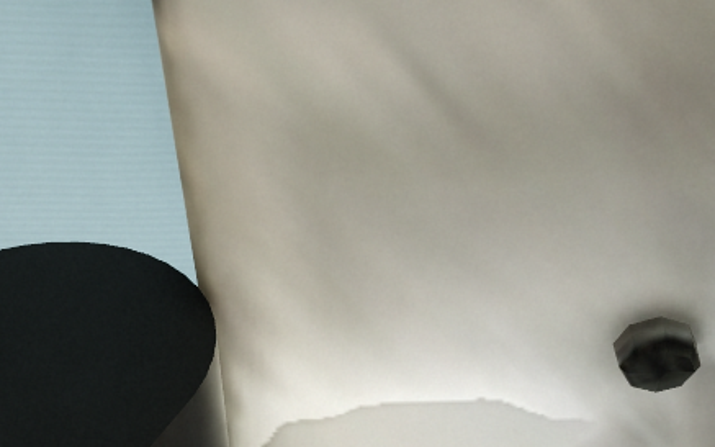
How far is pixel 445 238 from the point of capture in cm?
8.5

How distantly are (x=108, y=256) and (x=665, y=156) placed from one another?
4.0 centimetres

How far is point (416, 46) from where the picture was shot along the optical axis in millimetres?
74

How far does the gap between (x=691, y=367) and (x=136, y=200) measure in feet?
0.372

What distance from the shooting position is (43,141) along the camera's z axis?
0.179 m

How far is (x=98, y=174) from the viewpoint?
0.184m

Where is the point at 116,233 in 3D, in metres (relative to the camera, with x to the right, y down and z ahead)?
(-0.037, 0.001, 0.193)

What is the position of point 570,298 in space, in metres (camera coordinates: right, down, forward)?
(0.015, 0.005, 0.090)

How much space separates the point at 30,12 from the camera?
6.41 inches

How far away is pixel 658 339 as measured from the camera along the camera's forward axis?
0.295ft

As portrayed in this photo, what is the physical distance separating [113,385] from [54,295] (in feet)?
0.037

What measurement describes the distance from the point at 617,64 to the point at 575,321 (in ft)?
0.076

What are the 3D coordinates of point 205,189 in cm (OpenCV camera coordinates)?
(-1.0, -0.2, 8.1)

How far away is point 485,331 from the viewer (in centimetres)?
9.2

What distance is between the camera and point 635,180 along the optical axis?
82 millimetres

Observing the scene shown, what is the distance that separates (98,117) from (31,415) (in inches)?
4.01

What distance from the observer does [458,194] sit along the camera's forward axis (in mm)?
82
